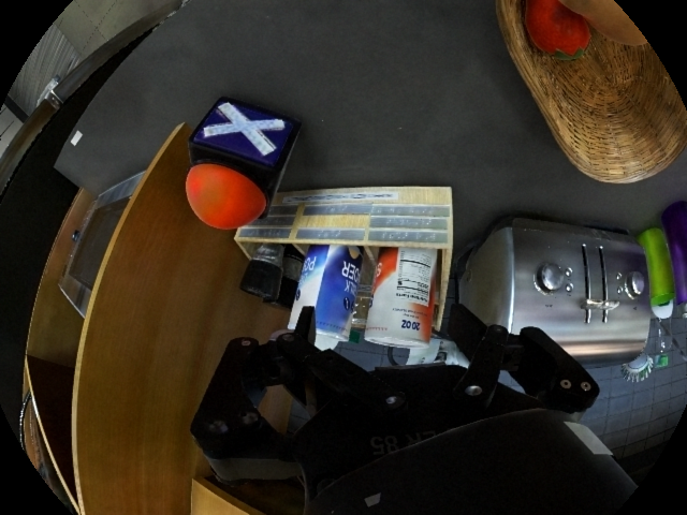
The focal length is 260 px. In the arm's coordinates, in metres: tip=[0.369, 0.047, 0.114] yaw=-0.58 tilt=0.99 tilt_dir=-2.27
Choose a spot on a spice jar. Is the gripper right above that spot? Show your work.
Spice jar: pixel (264, 269)
Going straight down, the gripper lands at: (400, 131)
Offset right in the picture ≈ -0.140 m
Offset up in the picture ≈ -0.154 m
Picture right, in the arm's axes = (cos(yaw), sin(yaw)) = (cos(-0.58), sin(-0.58)) = (0.836, -0.548)
Picture up, in the arm's axes = (-sin(yaw), cos(yaw)) = (0.548, 0.836)
Move = offset right × picture right + offset up × picture up = -0.140 × (0.836, -0.548) + (-0.154) × (0.548, 0.836) = (-0.201, -0.052) m
Goal = tip + move = (0.369, 0.047) + (-0.201, -0.052) = (0.168, -0.005) m
Length of the move = √((-0.201)² + (-0.052)²) = 0.208 m
Lined up (within 0.02 m)? 0.208 ≥ 0.02, so no
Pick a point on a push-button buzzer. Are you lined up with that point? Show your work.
Push-button buzzer: pixel (237, 185)
Going straight down, the gripper lands at: (400, 131)
Offset right in the picture ≈ -0.136 m
Offset up in the picture ≈ -0.003 m
Picture right, in the arm's axes = (cos(yaw), sin(yaw)) = (cos(-0.58), sin(-0.58)) = (0.836, -0.548)
Picture up, in the arm's axes = (-sin(yaw), cos(yaw)) = (0.548, 0.836)
Move = offset right × picture right + offset up × picture up = -0.136 × (0.836, -0.548) + (-0.003) × (0.548, 0.836) = (-0.115, 0.072) m
Goal = tip + move = (0.369, 0.047) + (-0.115, 0.072) = (0.254, 0.119) m
Length of the move = √((-0.115)² + 0.072²) = 0.136 m
Lined up (within 0.02 m)? 0.136 ≥ 0.02, so no
